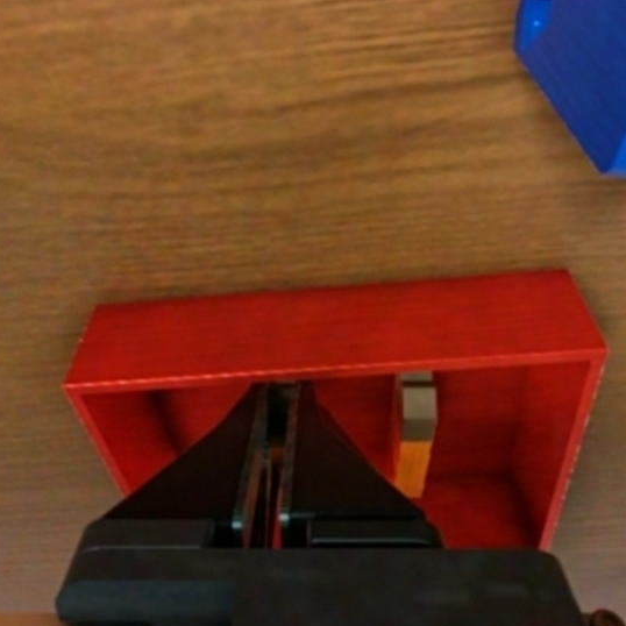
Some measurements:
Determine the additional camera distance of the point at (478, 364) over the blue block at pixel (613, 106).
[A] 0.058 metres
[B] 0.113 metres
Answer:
A
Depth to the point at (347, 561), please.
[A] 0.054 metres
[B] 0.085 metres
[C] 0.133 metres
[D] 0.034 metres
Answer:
B
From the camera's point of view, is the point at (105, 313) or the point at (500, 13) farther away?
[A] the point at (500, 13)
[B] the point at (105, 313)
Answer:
B
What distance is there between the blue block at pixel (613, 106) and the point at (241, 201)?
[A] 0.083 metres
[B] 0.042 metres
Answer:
A
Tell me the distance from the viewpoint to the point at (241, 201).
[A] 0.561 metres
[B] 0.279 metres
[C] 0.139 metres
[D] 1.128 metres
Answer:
C
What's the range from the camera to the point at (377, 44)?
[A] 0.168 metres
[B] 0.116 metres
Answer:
B
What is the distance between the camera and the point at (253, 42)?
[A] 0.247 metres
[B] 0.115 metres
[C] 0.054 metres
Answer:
B
